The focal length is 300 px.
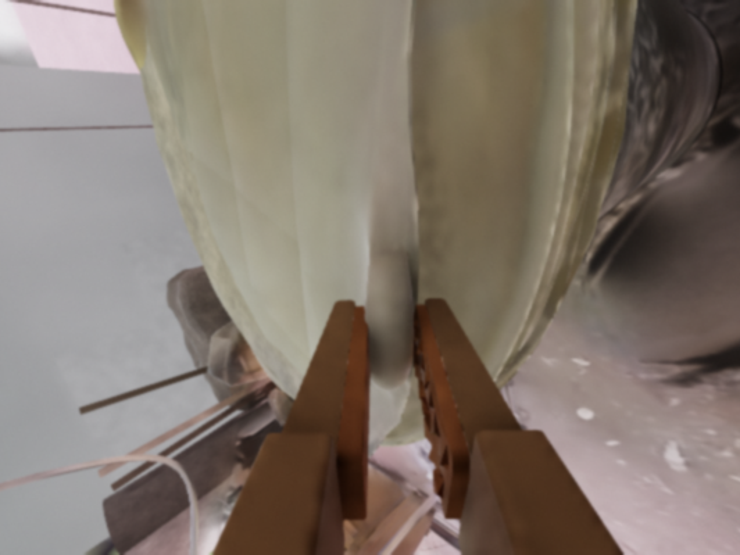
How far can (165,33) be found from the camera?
0.719 ft

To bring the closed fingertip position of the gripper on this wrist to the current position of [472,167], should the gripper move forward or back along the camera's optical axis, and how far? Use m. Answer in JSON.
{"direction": "forward", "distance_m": 0.019}

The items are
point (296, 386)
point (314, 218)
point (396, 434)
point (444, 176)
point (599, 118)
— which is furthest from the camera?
point (296, 386)

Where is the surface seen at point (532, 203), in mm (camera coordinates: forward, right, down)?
(77, 41, -19)

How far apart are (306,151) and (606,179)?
0.099 metres

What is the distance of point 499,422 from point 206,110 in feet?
0.835

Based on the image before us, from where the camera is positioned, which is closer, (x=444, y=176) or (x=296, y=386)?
(x=444, y=176)

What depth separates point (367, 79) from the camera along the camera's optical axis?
0.238ft

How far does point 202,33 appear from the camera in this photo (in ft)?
0.580

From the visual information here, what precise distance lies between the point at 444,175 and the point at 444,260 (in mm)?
29

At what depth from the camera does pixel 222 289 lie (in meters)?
0.334

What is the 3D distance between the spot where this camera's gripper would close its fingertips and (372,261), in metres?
0.017

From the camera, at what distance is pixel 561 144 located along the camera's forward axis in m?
0.068

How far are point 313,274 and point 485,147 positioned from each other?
96mm

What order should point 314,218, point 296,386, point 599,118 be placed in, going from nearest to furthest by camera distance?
1. point 599,118
2. point 314,218
3. point 296,386

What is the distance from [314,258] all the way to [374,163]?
0.079m

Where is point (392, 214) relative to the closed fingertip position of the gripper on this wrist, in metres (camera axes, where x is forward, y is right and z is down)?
(-0.004, 0.000, -0.024)

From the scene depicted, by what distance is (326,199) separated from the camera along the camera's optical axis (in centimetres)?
11.1

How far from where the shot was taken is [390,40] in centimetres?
6.2

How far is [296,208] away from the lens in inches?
5.84

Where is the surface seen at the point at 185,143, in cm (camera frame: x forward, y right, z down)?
(27.8, -16.9, -12.2)

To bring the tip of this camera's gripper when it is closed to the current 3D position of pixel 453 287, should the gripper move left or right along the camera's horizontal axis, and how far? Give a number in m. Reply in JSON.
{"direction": "right", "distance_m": 0.025}

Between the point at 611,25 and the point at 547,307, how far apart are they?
0.074 meters

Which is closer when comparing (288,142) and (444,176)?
(444,176)

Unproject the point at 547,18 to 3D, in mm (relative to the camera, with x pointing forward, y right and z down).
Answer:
(64, 37, -55)

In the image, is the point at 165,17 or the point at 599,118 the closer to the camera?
the point at 599,118

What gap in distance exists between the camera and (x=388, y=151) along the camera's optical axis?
0.211 feet
